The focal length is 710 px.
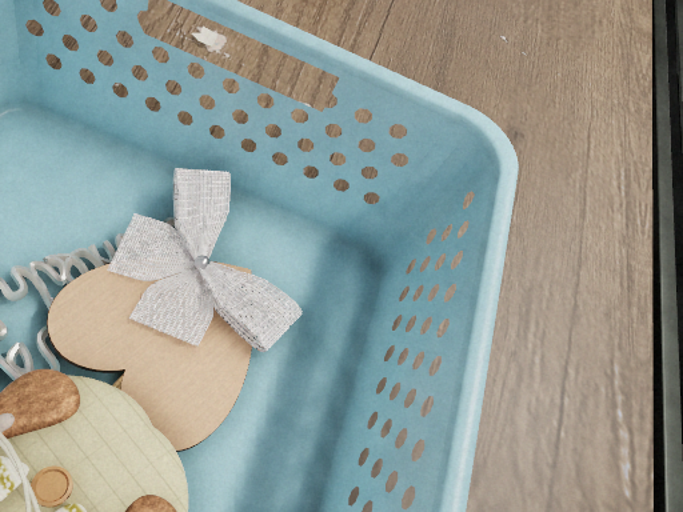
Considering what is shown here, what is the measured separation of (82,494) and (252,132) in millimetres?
149

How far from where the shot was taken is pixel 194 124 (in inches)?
11.54

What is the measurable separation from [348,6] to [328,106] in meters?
0.082

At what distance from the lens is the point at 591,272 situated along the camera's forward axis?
0.364m

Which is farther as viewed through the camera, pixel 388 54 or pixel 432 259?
pixel 388 54

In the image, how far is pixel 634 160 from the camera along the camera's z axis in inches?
16.57

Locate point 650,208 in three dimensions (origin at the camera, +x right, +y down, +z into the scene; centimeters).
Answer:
(17.5, -2.7, 40.3)

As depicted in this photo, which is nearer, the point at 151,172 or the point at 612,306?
the point at 151,172

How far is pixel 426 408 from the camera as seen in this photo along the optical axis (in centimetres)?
29.4

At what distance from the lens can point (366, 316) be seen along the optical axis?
0.304m

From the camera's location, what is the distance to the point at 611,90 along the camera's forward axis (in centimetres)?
45.0

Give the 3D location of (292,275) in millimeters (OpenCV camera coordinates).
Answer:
(-21, 8, 304)

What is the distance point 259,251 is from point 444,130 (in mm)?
94

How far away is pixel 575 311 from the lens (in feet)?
1.138

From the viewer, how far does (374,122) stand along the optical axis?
275mm

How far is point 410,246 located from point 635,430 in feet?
0.444

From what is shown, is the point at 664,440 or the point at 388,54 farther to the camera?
the point at 388,54

